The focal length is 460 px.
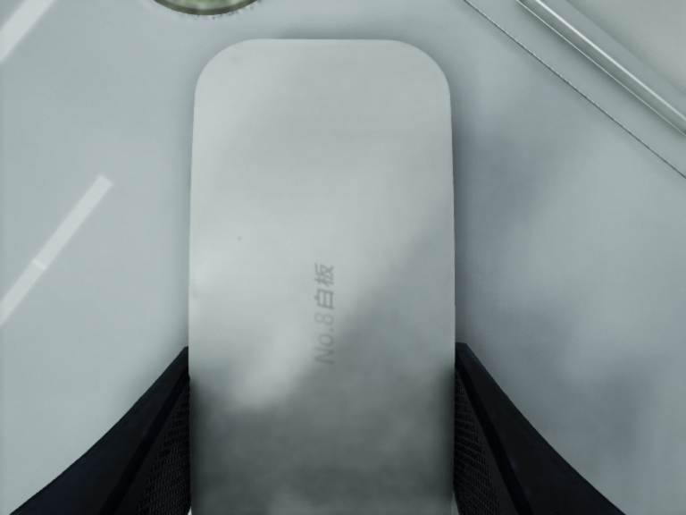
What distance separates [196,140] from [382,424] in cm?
7.6

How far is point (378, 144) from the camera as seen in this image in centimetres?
10.3

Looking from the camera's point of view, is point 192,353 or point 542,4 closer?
point 192,353

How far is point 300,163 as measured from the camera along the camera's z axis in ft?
0.33

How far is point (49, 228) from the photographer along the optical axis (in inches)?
5.12

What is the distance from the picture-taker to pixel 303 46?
0.11 metres

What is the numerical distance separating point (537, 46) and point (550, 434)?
0.11m

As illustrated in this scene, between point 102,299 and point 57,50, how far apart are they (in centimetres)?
7.3

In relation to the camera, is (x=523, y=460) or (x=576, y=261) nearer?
(x=523, y=460)

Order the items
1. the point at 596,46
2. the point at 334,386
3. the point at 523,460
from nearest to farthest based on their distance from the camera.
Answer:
the point at 523,460, the point at 334,386, the point at 596,46

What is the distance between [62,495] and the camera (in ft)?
0.23

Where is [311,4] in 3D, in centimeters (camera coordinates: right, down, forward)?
(-0.9, -7.4, 13.2)

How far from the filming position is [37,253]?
0.13 metres

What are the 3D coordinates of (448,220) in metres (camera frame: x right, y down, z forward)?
(0.024, -0.008, 0.103)

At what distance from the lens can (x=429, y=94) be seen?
0.11 m

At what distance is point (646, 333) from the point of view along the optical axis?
0.13 metres
